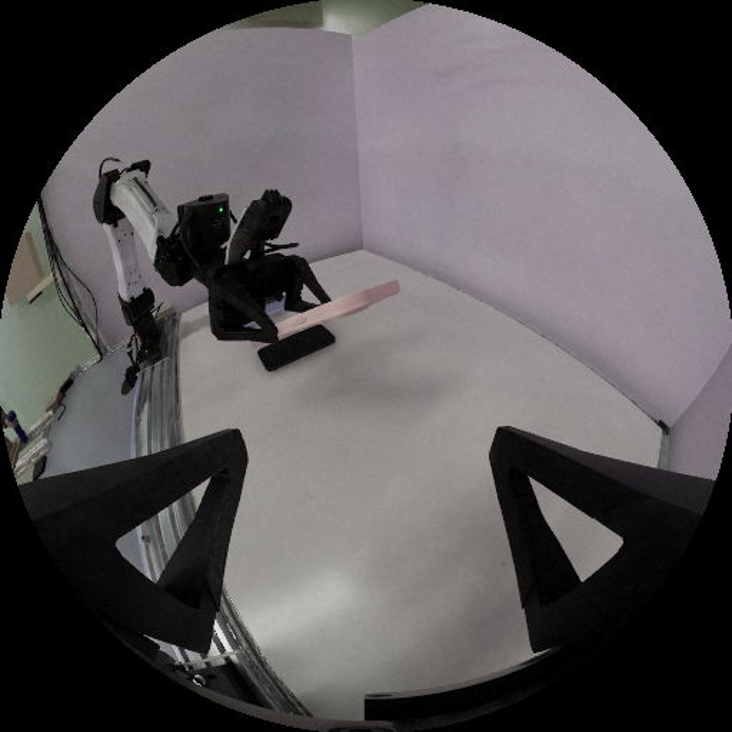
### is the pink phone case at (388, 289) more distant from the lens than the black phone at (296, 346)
No.

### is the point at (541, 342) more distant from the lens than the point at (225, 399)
Yes.

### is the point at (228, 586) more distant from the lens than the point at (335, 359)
No.

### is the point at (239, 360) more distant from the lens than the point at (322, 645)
Yes.

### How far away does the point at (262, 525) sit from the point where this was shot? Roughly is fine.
~24 centimeters.

